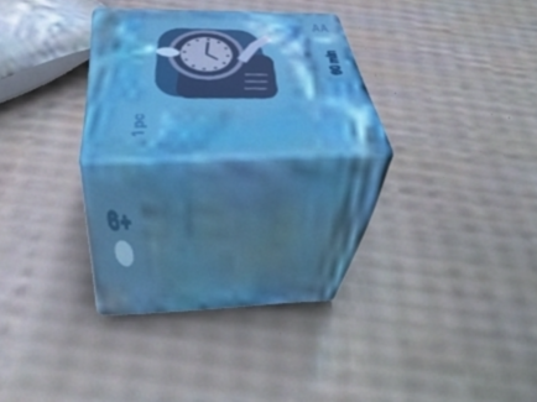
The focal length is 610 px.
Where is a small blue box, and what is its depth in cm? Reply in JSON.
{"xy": [189, 162], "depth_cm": 16.0}
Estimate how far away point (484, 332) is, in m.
0.222
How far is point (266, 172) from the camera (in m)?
0.166
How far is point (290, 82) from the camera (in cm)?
18.4
